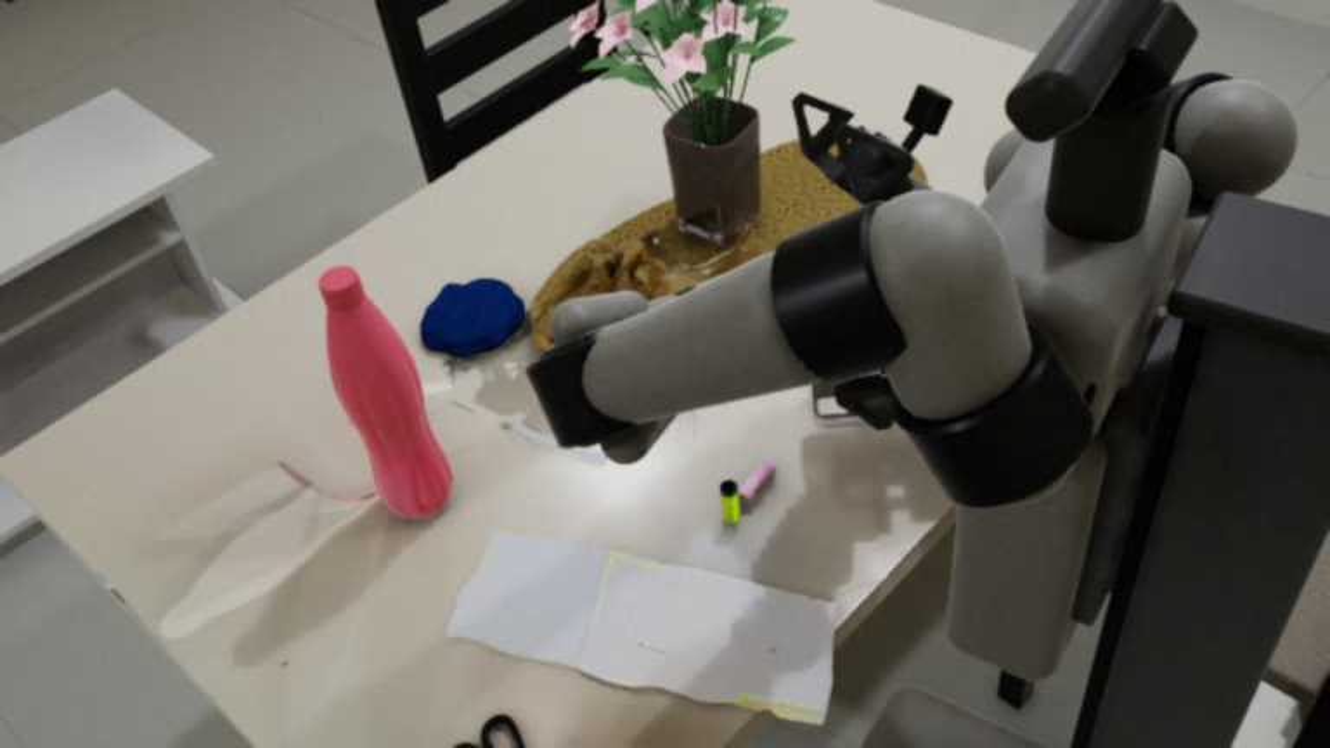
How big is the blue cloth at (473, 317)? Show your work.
Real size: about 12.2 cm
Endpoints: (421, 325), (524, 310)
Size in pixels = sqrt((524 - 421)^2 + (325 - 310)^2) = 104 px
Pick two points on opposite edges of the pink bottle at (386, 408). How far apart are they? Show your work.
Real size: about 7.1 cm
Endpoints: (353, 423), (423, 393)
Size in pixels = sqrt((423 - 353)^2 + (423 - 393)^2) = 76 px
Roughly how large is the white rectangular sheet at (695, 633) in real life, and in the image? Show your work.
Real size: about 36.0 cm
Endpoints: (466, 583), (832, 664)
Size in pixels = sqrt((832 - 466)^2 + (664 - 583)^2) = 375 px
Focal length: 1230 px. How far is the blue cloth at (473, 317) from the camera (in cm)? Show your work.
Distance = focal length * real size / size in pixels = 1230 * 12.2 / 104 = 144.3 cm
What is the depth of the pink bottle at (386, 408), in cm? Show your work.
Distance = focal length * real size / size in pixels = 1230 * 7.1 / 76 = 114.9 cm
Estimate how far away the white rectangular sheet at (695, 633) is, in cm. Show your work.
Distance = focal length * real size / size in pixels = 1230 * 36.0 / 375 = 118.1 cm
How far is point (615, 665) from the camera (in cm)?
111.1
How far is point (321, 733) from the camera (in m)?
1.098
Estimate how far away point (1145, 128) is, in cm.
68.1
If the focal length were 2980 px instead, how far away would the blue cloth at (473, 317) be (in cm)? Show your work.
Distance = focal length * real size / size in pixels = 2980 * 12.2 / 104 = 349.6 cm
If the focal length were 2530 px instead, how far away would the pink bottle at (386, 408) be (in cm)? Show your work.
Distance = focal length * real size / size in pixels = 2530 * 7.1 / 76 = 236.4 cm
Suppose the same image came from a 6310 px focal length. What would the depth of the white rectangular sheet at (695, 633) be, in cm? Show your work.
Distance = focal length * real size / size in pixels = 6310 * 36.0 / 375 = 605.8 cm
